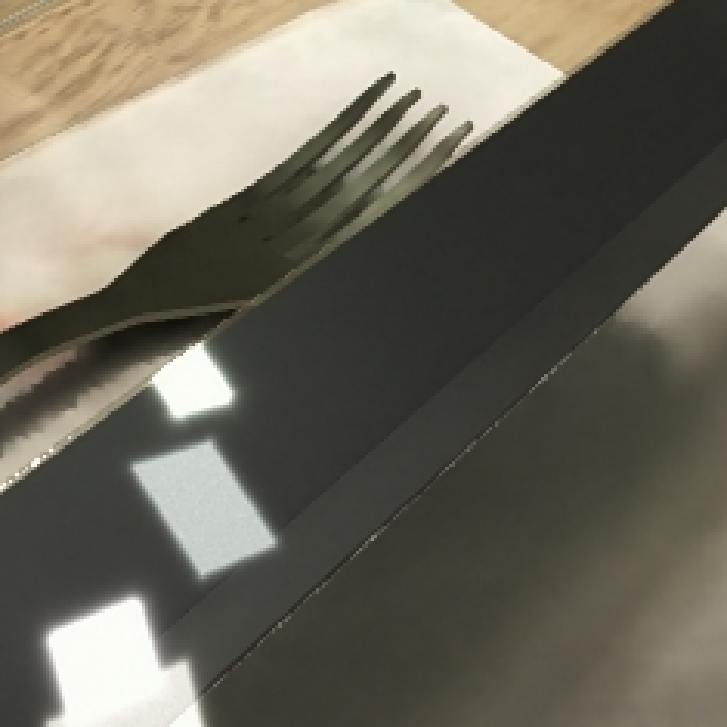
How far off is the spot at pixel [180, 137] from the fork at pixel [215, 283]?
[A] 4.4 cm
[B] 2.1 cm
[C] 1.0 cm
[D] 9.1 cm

[A] 4.4 cm

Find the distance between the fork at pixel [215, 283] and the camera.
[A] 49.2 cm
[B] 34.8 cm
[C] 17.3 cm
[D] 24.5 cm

[D] 24.5 cm

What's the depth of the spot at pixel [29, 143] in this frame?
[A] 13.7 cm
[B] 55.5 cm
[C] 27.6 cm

[C] 27.6 cm

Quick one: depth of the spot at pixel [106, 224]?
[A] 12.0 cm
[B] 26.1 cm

[B] 26.1 cm

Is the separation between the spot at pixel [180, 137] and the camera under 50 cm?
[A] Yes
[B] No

[A] Yes

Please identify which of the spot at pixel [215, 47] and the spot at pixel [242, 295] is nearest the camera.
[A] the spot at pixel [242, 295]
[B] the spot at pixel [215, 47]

[A] the spot at pixel [242, 295]

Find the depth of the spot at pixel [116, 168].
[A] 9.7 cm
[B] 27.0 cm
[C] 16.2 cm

[B] 27.0 cm

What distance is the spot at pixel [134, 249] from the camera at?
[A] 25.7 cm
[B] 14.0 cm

[A] 25.7 cm

